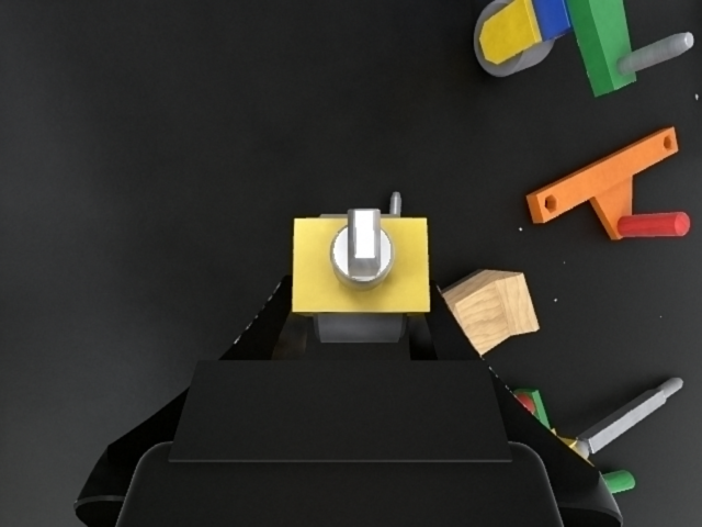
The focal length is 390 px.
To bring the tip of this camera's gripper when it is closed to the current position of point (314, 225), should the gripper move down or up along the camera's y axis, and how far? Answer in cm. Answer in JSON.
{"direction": "up", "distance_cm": 2.1}

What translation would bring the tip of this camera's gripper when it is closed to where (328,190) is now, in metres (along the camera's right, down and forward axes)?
(-0.014, -0.051, 0.084)

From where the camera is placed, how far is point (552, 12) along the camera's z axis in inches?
7.73

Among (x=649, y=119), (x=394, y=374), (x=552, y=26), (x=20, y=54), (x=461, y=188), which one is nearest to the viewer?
(x=394, y=374)

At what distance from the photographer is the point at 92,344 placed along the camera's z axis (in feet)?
0.566

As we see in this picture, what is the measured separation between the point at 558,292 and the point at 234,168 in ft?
0.784

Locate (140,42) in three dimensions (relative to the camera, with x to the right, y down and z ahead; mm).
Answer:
(-93, -98, 174)

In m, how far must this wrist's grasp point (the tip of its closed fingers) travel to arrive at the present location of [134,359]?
0.117

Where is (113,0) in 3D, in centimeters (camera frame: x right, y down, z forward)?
(-10.2, -11.3, 16.9)

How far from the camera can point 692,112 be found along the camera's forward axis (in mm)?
343

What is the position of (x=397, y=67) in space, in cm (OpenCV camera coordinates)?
(2.7, -11.2, 22.6)

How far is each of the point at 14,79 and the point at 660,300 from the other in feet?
1.480

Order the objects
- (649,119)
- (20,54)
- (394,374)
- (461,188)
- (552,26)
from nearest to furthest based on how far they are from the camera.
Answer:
(394,374), (20,54), (552,26), (461,188), (649,119)

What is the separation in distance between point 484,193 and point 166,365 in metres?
0.209

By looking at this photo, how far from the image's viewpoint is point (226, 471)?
5.5 cm

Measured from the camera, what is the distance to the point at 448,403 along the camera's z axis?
0.060m

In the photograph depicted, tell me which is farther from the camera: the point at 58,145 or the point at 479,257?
the point at 479,257

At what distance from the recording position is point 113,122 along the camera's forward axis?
172mm

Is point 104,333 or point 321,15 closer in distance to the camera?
point 104,333

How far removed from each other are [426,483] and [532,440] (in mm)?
27

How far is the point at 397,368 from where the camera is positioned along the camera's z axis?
0.212 feet

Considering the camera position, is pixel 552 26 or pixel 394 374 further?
pixel 552 26

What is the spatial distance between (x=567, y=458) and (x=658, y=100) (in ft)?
1.232

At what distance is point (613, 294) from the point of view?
0.312 m

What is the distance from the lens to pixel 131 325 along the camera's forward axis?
17.8 centimetres

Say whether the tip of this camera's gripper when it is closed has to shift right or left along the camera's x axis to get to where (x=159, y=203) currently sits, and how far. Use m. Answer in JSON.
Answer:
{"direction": "left", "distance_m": 0.090}

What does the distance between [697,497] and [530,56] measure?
17.25 inches
